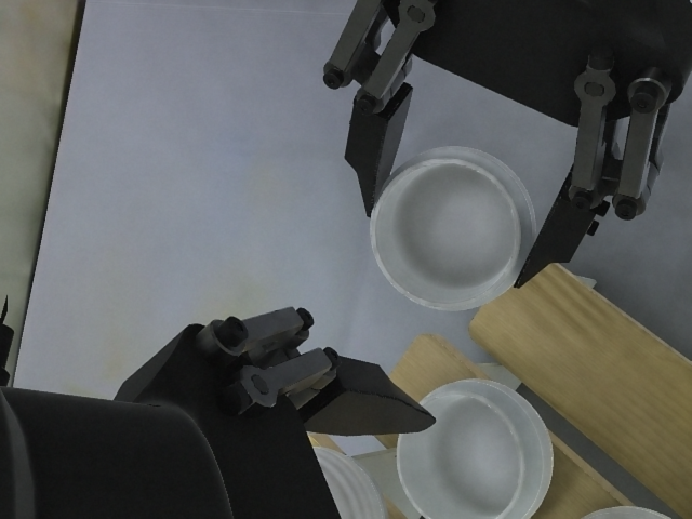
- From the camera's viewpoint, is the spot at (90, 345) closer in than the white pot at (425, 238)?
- no
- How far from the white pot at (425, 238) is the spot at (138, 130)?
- 0.352 metres
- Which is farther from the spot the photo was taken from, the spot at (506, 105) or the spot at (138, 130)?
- the spot at (138, 130)
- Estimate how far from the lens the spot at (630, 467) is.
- 0.384 metres
